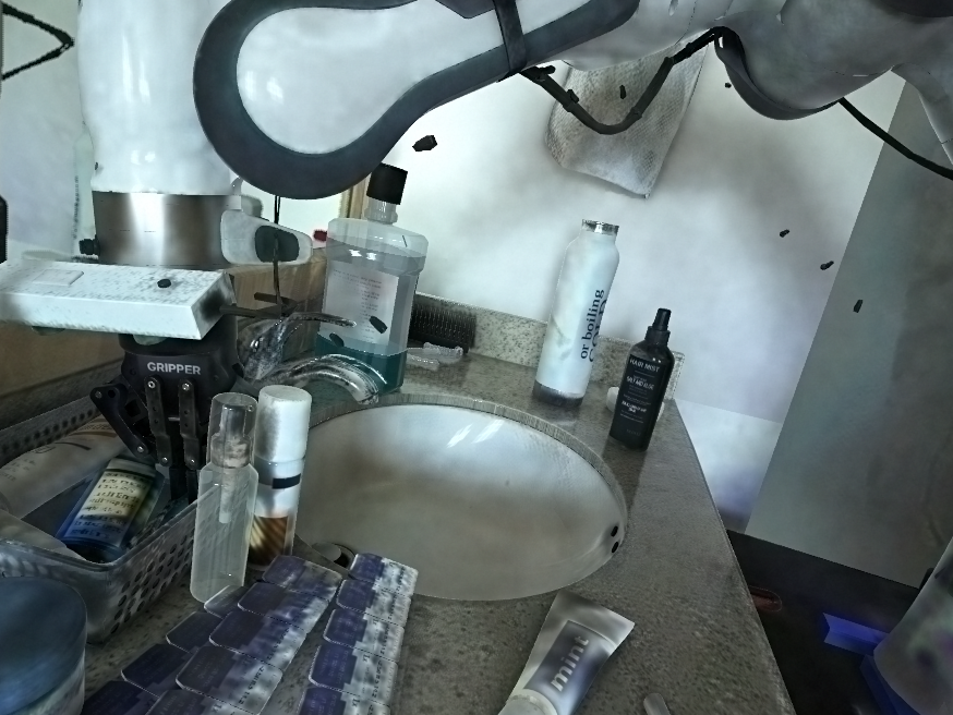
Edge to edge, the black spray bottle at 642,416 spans 5.4 cm.
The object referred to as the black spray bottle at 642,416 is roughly 13.5 cm long.
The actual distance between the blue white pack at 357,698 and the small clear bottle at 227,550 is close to 12.0 cm.
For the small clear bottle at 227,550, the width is 3.3 cm.
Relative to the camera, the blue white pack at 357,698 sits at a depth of 32.1 cm.
